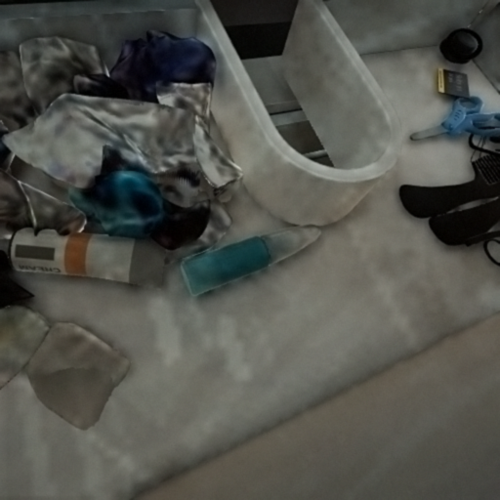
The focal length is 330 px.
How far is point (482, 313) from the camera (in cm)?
29.1
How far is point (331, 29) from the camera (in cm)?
29.4
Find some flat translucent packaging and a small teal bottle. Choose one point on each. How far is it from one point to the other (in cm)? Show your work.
Flat translucent packaging: at (81, 378), depth ≈ 21.3 cm
Small teal bottle: at (238, 261), depth ≈ 23.8 cm
Offset in the image plane ≈ 12.6 cm
Depth offset = 23.8 − 21.3 = 2.5 cm
Straight-line distance = √(offset in the image plane² + depth offset²) = √(12.6² + 2.5²) = 12.8 cm
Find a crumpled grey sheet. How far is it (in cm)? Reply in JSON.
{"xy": [138, 131], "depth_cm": 20.7}
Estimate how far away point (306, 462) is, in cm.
13.6
